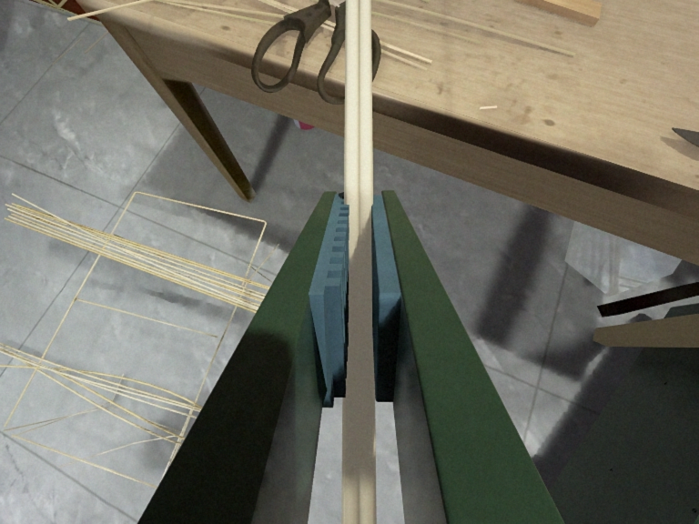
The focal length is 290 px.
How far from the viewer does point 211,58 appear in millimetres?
325

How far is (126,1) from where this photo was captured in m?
0.310

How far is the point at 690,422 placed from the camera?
36.9 cm

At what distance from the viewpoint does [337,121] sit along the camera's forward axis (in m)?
0.326

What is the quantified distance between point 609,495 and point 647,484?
0.165 ft

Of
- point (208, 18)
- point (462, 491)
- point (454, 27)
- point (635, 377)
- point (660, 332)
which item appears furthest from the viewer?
point (635, 377)

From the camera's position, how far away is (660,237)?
0.884 ft

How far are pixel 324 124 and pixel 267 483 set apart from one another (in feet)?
1.198

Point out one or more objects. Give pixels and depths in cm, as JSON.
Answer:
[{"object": "thin pale wooden stick", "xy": [366, 502], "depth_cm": 5.8}, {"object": "black handled shears", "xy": [317, 14], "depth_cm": 26.5}]

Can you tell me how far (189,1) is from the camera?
0.297m

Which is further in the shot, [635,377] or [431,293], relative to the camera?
[635,377]

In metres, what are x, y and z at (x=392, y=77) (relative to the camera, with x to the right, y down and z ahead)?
(0.038, -0.163, 0.259)

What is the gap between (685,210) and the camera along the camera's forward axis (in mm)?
228

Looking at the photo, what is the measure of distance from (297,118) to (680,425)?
2.047ft

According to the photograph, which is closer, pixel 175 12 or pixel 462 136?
pixel 462 136

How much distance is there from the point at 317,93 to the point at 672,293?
0.620 metres

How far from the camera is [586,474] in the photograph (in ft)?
1.426

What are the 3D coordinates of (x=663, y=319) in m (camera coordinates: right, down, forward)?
(0.488, 0.090, 0.454)
